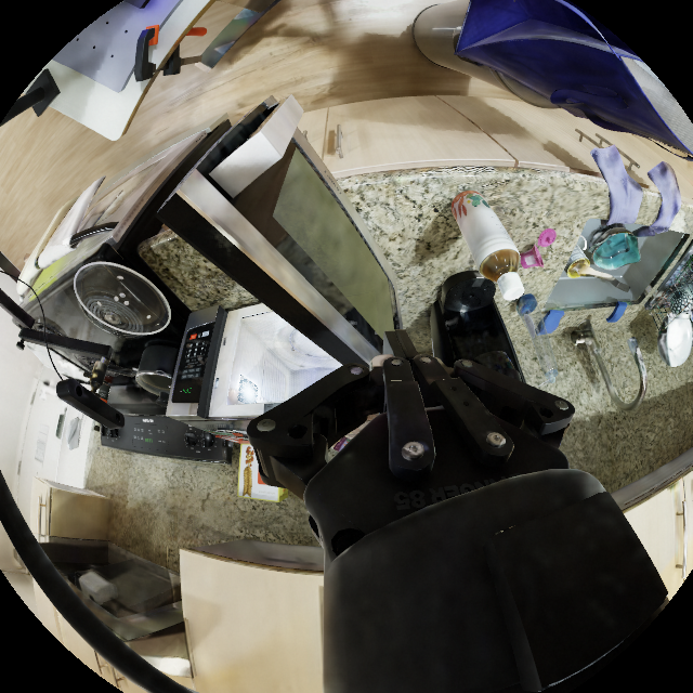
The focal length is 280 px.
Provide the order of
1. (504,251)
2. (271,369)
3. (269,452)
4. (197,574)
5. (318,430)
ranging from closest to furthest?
(269,452) → (318,430) → (504,251) → (197,574) → (271,369)

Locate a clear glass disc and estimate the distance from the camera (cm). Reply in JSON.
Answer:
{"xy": [114, 291], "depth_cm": 46.2}

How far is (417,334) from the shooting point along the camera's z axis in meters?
0.795

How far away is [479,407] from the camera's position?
86 millimetres

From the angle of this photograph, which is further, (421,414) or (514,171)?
(514,171)

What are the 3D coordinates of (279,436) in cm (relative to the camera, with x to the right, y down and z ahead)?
(-2.0, 2.7, 8.2)

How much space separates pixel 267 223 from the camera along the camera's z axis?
0.186m

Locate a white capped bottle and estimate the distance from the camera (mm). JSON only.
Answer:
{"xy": [487, 234], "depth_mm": 335}

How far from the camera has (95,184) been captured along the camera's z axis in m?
0.475

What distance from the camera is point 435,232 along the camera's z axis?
48.0 cm

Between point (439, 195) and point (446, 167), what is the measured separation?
0.051 meters

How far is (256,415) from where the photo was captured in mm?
475

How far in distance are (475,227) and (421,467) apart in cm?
38.8

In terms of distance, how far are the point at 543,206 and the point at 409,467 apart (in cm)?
56.8

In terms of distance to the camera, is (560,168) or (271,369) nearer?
(560,168)

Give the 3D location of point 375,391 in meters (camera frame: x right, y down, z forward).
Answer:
(0.012, 0.019, 0.117)

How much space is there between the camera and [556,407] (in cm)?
8.7

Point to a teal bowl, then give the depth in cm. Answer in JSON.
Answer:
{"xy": [604, 252], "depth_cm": 61.6}

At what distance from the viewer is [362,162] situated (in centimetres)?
48.1

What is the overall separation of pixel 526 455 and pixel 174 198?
191 mm
